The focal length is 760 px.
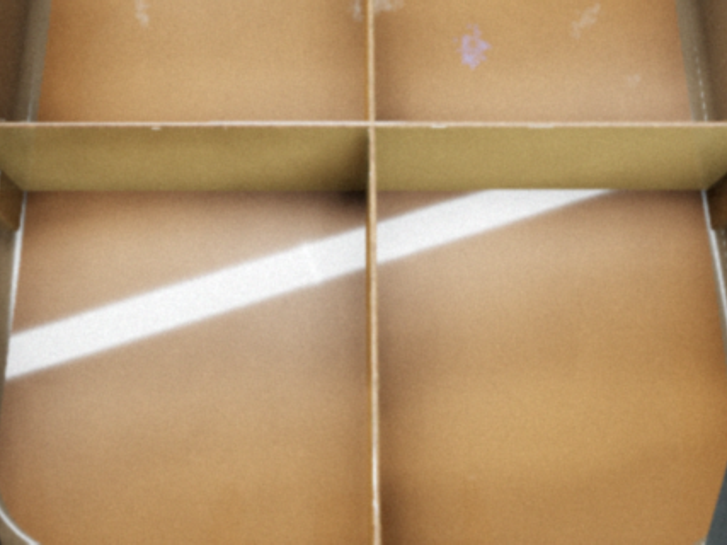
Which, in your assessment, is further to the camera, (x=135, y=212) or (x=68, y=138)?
(x=135, y=212)

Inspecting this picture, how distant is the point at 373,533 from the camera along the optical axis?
0.186 m

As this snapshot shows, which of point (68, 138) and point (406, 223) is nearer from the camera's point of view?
point (68, 138)

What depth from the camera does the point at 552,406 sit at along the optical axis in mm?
242

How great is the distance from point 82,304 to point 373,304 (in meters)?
0.105

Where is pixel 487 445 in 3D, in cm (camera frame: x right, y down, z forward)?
(3.9, 5.4, 23.8)

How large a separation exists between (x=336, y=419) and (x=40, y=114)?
14.9cm

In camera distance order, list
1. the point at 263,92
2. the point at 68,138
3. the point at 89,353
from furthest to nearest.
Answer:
1. the point at 263,92
2. the point at 89,353
3. the point at 68,138

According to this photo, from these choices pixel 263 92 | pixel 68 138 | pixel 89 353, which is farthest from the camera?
pixel 263 92

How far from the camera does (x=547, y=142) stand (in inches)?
8.94

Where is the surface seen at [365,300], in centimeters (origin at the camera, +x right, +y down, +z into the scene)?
(0.1, 0.9, 25.1)

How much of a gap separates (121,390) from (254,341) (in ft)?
0.146

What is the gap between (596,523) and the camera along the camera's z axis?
0.763 ft

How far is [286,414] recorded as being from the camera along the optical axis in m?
0.240

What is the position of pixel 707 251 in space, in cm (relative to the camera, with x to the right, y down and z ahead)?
(11.5, -0.7, 25.8)

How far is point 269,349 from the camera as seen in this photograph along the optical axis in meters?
0.245

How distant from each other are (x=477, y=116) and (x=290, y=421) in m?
0.123

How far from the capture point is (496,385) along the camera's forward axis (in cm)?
24.4

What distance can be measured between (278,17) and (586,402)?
17.3cm

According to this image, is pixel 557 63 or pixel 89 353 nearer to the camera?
pixel 89 353

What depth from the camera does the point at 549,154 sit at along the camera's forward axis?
235mm

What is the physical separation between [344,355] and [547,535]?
0.269 ft

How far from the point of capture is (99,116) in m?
0.267
